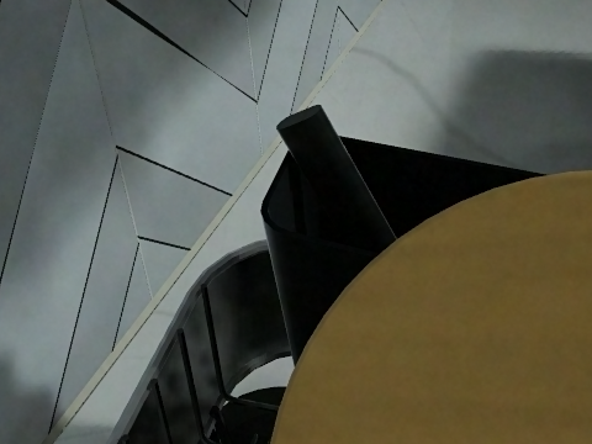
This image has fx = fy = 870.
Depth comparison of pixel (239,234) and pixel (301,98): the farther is pixel (301,98).
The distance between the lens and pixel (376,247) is 11 inches.
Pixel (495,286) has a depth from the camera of 6 inches.
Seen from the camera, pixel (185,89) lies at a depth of 19 inches.
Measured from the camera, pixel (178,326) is 12 inches away.
